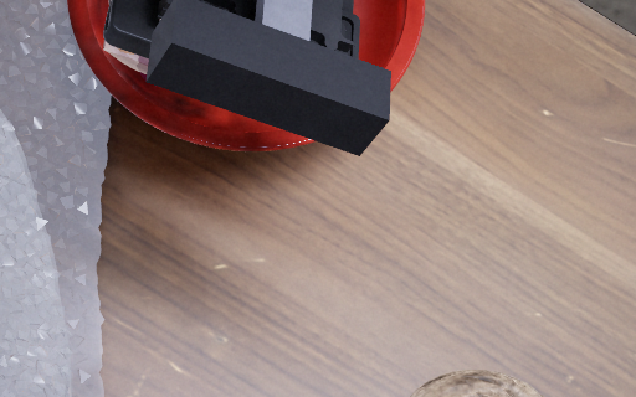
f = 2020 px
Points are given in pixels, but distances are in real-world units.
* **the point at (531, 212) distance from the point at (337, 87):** 21.7 cm.
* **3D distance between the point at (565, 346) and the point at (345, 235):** 11.4 cm.
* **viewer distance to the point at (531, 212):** 95.2 cm.
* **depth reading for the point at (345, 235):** 93.9 cm.
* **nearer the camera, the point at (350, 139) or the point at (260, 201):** The point at (350, 139).
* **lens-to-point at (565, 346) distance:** 92.5 cm.
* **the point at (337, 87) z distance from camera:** 76.3 cm.
